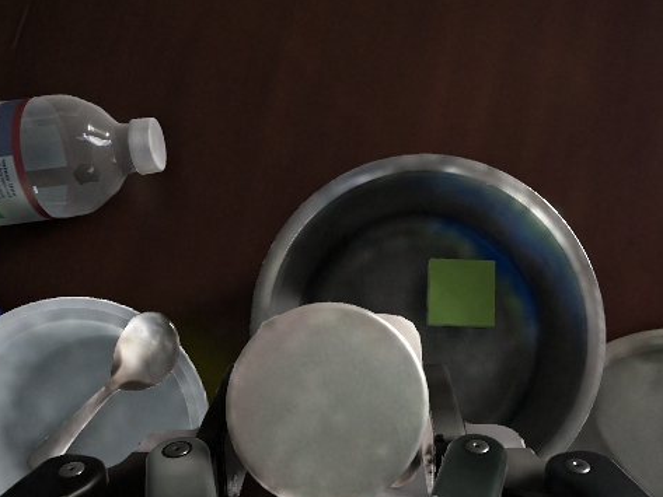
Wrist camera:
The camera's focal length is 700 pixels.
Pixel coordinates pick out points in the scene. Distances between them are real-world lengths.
Distance (the point at 253,356, the point at 51,249) = 11.6 in
the point at 253,356 z-depth = 5.8 in
the point at 473,360 camera distance = 14.8 in
the point at 415,296 depth value = 15.1 in
camera depth of the point at 388,209 = 14.5 in
depth at the point at 583,72 = 15.8 in
larger camera distance the point at 250,357 or the point at 51,249 = the point at 51,249
